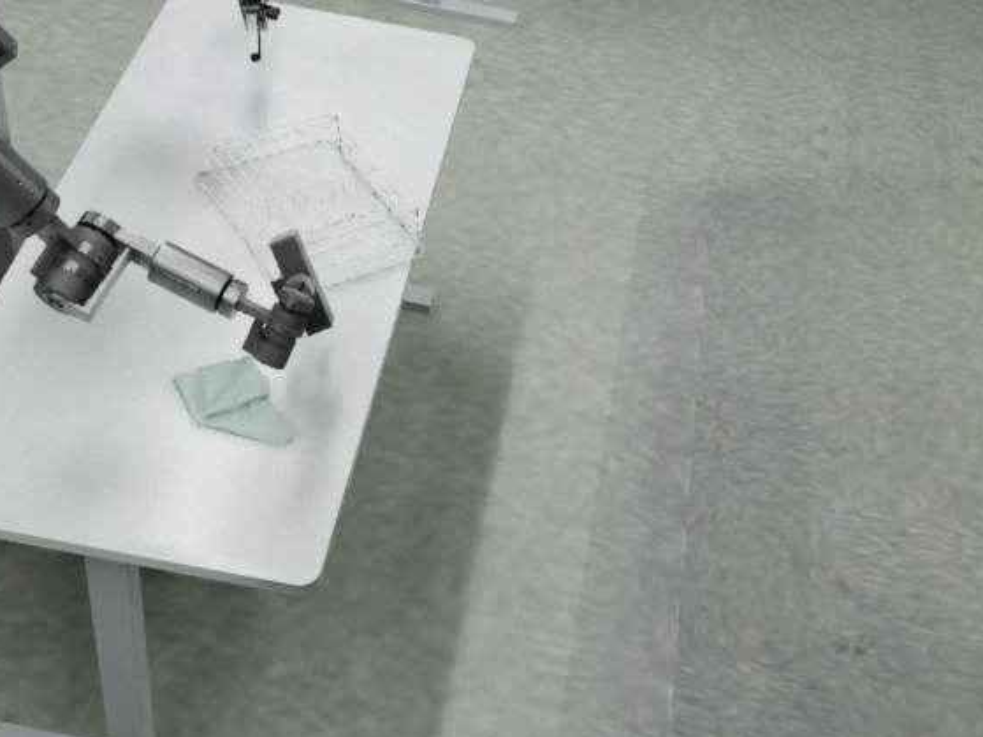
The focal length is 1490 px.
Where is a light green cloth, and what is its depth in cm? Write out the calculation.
Pixel: (213, 387)
Edge pixels: (203, 425), (270, 384)
Apparent span = √((270 - 203)² + (425 - 384)²) = 79 px
Actual span ≈ 13.9 cm
Distance = focal length × actual span / apparent span = 1490 × 13.9 / 79 = 262.2 cm
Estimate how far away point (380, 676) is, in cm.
309.3
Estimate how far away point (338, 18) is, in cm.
339.1
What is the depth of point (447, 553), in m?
3.338
